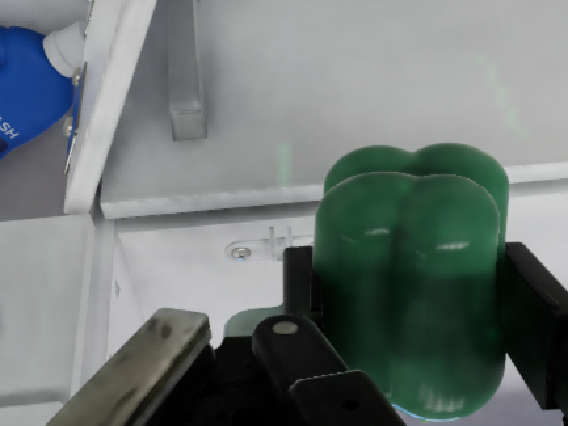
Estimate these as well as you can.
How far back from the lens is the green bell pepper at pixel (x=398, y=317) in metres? About 0.144 m
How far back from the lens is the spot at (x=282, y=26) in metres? About 0.330 m
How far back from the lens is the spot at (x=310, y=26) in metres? About 0.330 m
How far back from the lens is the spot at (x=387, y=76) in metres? About 0.304 m
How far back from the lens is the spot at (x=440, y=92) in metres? About 0.297 m
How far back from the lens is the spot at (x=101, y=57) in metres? About 0.236 m
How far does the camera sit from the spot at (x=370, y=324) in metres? About 0.147 m
